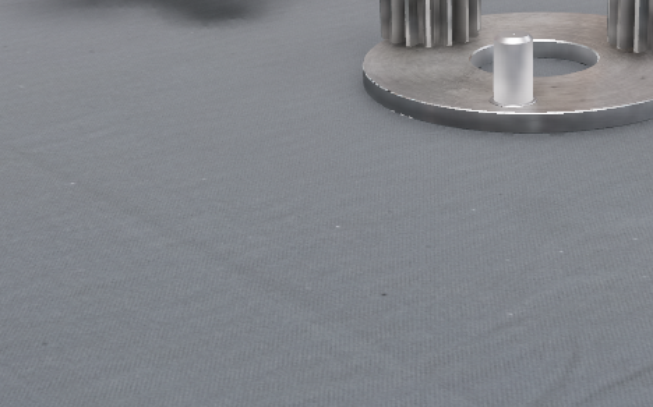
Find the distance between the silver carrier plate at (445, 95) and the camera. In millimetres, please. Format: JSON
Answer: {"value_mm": 614}
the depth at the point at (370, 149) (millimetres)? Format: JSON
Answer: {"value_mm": 586}
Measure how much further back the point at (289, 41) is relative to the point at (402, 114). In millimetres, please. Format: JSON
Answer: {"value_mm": 102}
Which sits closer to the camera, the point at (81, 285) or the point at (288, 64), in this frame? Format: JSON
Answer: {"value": "point at (81, 285)"}
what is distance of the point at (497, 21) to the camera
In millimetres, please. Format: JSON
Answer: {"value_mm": 705}
